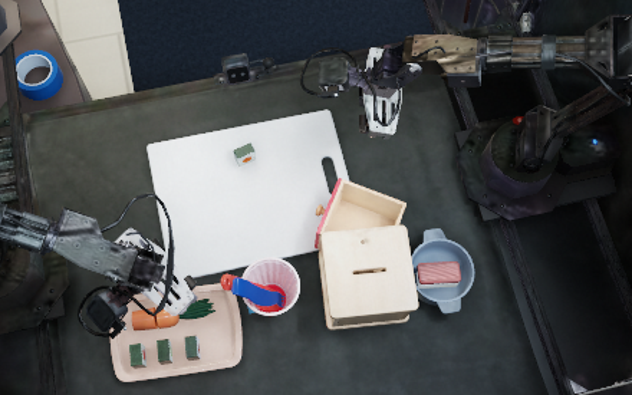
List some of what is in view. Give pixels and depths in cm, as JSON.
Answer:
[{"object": "light wooden box", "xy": [391, 286], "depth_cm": 122.4}, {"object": "tape roll", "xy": [39, 59], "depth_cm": 166.5}, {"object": "blue utensil", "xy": [247, 286], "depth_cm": 118.1}]

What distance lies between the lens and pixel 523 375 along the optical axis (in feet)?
4.250

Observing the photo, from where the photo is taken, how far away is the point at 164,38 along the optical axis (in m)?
2.367

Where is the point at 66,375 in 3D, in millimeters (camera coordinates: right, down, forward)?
(-427, 305, 1266)

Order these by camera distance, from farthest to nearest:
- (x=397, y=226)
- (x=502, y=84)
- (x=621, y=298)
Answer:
1. (x=502, y=84)
2. (x=621, y=298)
3. (x=397, y=226)

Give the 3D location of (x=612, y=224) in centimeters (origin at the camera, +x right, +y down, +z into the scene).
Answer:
(56.1, 5.2, 139.1)

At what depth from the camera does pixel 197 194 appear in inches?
54.30

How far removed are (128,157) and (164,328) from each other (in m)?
0.344

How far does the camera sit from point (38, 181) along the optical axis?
54.52 inches

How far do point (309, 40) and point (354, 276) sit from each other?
1.323 m

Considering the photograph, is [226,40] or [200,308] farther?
[226,40]

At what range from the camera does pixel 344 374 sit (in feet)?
4.214

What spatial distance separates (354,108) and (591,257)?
53.3 centimetres

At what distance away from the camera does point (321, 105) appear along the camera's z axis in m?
1.463

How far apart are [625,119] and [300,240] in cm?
62.8

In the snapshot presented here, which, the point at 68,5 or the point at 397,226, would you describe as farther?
the point at 68,5

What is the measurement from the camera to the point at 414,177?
1.418m

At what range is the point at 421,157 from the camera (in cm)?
143.3
